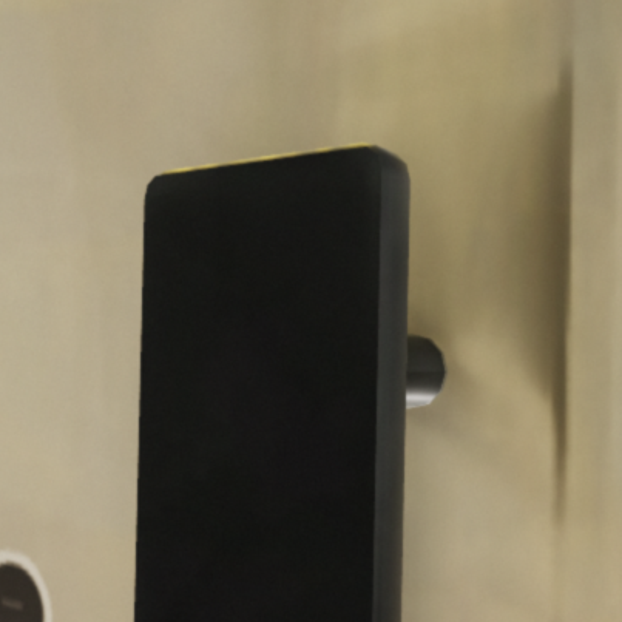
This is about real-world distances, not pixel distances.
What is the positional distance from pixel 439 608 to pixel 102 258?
7.9 centimetres

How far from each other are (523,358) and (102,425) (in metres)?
0.073

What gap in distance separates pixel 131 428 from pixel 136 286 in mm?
23

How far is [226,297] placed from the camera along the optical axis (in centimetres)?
8.7

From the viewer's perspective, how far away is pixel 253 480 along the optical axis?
0.084 metres

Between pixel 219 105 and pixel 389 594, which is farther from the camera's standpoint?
pixel 219 105

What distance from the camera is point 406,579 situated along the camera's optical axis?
0.113 meters

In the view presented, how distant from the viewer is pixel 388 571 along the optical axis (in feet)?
0.256

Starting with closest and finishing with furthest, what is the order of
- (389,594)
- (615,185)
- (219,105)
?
(389,594), (615,185), (219,105)

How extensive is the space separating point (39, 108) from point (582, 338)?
0.107 metres

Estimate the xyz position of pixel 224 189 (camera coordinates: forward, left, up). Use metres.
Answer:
(0.088, 0.009, 0.012)

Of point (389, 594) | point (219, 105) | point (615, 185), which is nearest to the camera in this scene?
point (389, 594)

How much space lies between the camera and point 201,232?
89 mm

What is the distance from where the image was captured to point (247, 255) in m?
0.086

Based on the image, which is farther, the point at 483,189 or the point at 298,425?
the point at 483,189

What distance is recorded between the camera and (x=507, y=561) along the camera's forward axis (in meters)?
0.109

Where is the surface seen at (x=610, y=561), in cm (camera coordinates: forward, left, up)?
(10.2, -3.4, -2.9)

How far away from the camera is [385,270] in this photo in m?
0.078

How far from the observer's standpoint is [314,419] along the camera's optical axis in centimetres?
8.1

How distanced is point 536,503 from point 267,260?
0.049 meters

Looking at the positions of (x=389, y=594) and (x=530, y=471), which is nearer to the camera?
(x=389, y=594)

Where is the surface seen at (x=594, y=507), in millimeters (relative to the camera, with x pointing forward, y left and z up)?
(104, -33, -23)

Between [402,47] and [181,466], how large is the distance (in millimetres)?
63
